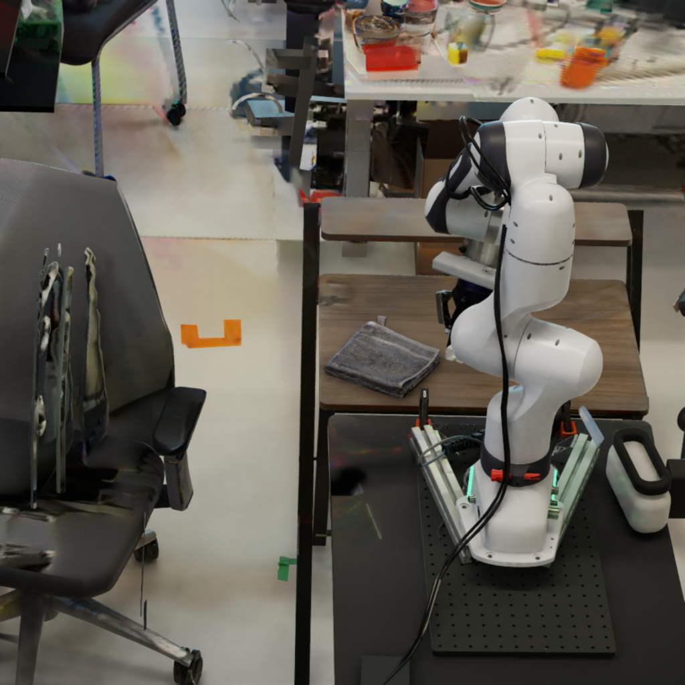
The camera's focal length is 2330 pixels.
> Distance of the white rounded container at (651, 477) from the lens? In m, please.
Approx. 4.04 m
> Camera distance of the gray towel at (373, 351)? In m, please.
Approx. 4.51 m
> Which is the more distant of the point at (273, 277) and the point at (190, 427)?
The point at (273, 277)
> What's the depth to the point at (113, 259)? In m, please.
Approx. 4.56 m
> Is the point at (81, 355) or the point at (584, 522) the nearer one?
The point at (584, 522)
